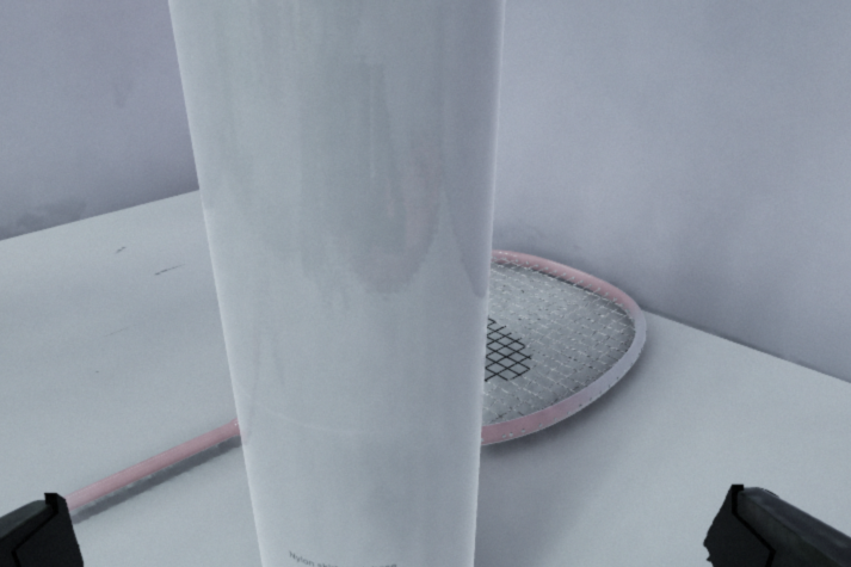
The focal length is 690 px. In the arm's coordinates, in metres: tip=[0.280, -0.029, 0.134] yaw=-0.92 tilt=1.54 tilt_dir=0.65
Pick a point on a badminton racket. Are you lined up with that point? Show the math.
Badminton racket: at (562, 408)
Going straight down, the gripper lands: below the picture
Gap right in the picture ≈ 0.076 m
Gap up in the picture ≈ 0.204 m
Picture right, in the arm's axes = (cos(yaw), sin(yaw)) = (cos(-0.92), sin(-0.92)) = (0.606, -0.796)
Picture up, in the arm's axes = (-sin(yaw), cos(yaw)) = (0.796, 0.606)
Move = gap right × picture right + gap up × picture up = 0.076 × (0.606, -0.796) + 0.204 × (0.796, 0.606) = (0.208, 0.063) m
Target = tip + move = (0.280, -0.029) + (0.208, 0.063) = (0.488, 0.034) m
Length of the move = √(0.208² + 0.063²) = 0.217 m
Lined up (within 0.02 m)? 0.217 ≥ 0.02, so no
